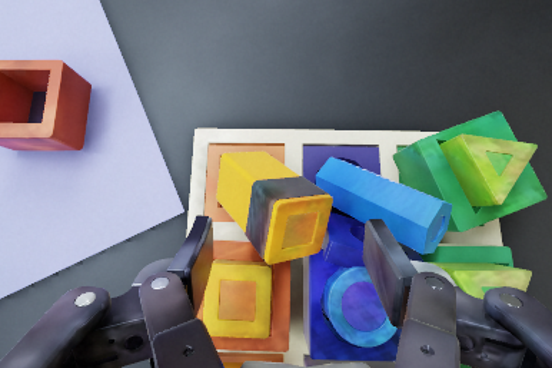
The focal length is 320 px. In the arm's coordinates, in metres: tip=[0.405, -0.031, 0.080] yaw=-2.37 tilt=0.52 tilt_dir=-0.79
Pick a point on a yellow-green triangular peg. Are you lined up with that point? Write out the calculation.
Yellow-green triangular peg: at (492, 179)
Spot straight below the gripper: (286, 230)
Error right in the picture ≈ 0.105 m
Error up in the picture ≈ 0.025 m
Picture right, in the arm's axes = (cos(yaw), sin(yaw)) = (cos(-2.37), sin(-2.37)) = (-0.717, -0.697)
Picture up, in the arm's axes = (-sin(yaw), cos(yaw)) = (0.697, -0.717)
Move = error right · picture right + error up · picture up = 0.105 · (-0.717, -0.697) + 0.025 · (0.697, -0.717) = (-0.058, -0.091) m
Goal = tip + move = (0.405, -0.031) + (-0.058, -0.091) = (0.347, -0.122) m
Length of the move = √((-0.058)² + (-0.091)²) = 0.108 m
Lined up (within 0.02 m)? 0.108 ≥ 0.02, so no
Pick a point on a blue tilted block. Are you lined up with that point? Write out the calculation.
Blue tilted block: at (405, 205)
Spot straight below the gripper: (286, 230)
Error right in the picture ≈ 0.064 m
Error up in the picture ≈ 0.013 m
Picture right, in the arm's axes = (cos(yaw), sin(yaw)) = (cos(-2.37), sin(-2.37)) = (-0.717, -0.697)
Picture up, in the arm's axes = (-sin(yaw), cos(yaw)) = (0.697, -0.717)
Move = error right · picture right + error up · picture up = 0.064 · (-0.717, -0.697) + 0.013 · (0.697, -0.717) = (-0.037, -0.054) m
Goal = tip + move = (0.405, -0.031) + (-0.037, -0.054) = (0.368, -0.085) m
Length of the move = √((-0.037)² + (-0.054)²) = 0.065 m
Lined up (within 0.02 m)? 0.065 ≥ 0.02, so no
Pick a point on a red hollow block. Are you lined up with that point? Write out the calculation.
Red hollow block: at (2, 96)
Spot straight below the gripper: (286, 230)
Error right in the picture ≈ -0.195 m
Error up in the picture ≈ 0.089 m
Picture right, in the arm's axes = (cos(yaw), sin(yaw)) = (cos(-2.37), sin(-2.37)) = (-0.717, -0.697)
Picture up, in the arm's axes = (-sin(yaw), cos(yaw)) = (0.697, -0.717)
Move = error right · picture right + error up · picture up = -0.195 · (-0.717, -0.697) + 0.089 · (0.697, -0.717) = (0.202, 0.072) m
Goal = tip + move = (0.405, -0.031) + (0.202, 0.072) = (0.607, 0.041) m
Length of the move = √(0.202² + 0.072²) = 0.214 m
Lined up (within 0.02 m)? 0.214 ≥ 0.02, so no
